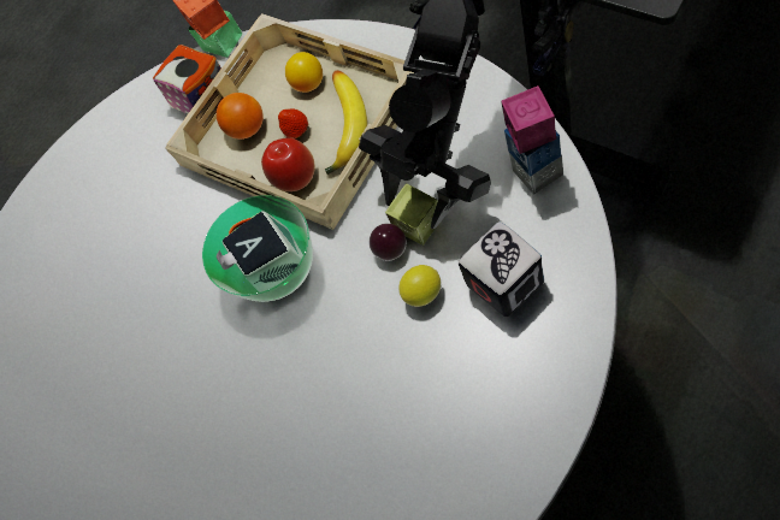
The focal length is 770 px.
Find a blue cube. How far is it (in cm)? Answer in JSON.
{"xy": [530, 159], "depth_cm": 103.3}
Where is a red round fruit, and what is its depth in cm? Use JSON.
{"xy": [295, 161], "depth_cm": 112.2}
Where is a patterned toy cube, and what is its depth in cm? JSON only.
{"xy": [191, 82], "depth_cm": 120.2}
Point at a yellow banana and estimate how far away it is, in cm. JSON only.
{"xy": [352, 119], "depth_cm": 116.8}
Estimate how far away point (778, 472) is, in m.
1.595
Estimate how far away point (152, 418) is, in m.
1.062
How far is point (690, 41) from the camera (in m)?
2.066
